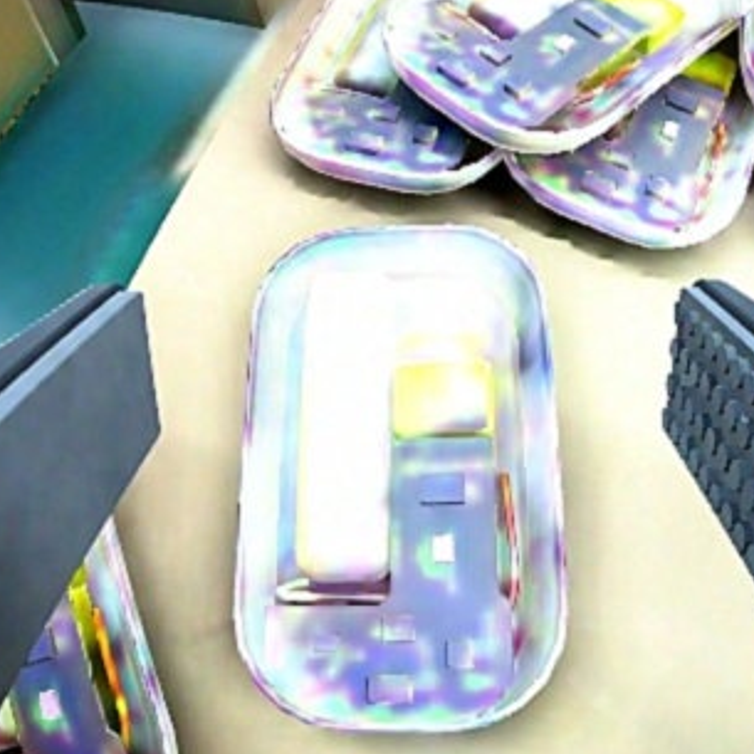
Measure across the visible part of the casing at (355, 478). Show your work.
Actual size ~ 5.2 cm
Opposite edges: (240, 478), (561, 478)
Apparent size = 561 - 240 = 321 px
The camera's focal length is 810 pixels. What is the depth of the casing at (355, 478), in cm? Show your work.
Distance from the camera = focal length * actual size / apparent size = 810 * 5.2 / 321 = 13.1 cm
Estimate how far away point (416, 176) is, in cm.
14.6
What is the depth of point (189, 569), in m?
0.136
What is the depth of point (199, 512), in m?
0.140
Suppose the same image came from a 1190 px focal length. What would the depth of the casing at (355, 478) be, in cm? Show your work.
Distance from the camera = focal length * actual size / apparent size = 1190 * 5.2 / 321 = 19.3 cm
